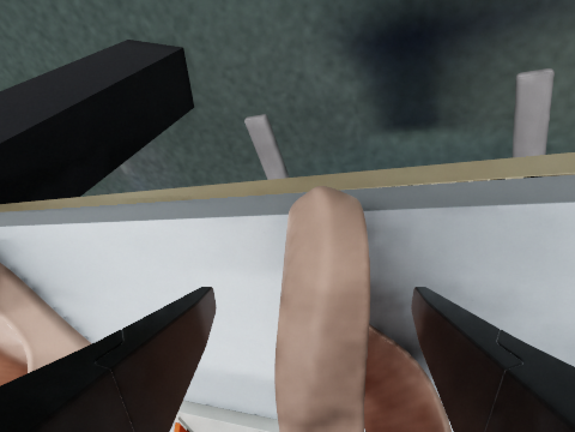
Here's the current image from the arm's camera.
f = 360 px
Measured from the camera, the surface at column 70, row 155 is sixty-two centimetres away.
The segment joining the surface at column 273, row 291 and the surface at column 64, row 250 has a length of sixteen centimetres.
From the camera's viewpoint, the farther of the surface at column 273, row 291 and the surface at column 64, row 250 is the surface at column 64, row 250.
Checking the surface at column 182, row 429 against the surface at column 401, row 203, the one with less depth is the surface at column 401, row 203.
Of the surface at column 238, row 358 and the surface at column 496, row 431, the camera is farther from the surface at column 238, row 358.
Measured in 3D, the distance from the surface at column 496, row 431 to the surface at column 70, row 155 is sixty-nine centimetres.
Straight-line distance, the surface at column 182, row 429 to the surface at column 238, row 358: nineteen centimetres.
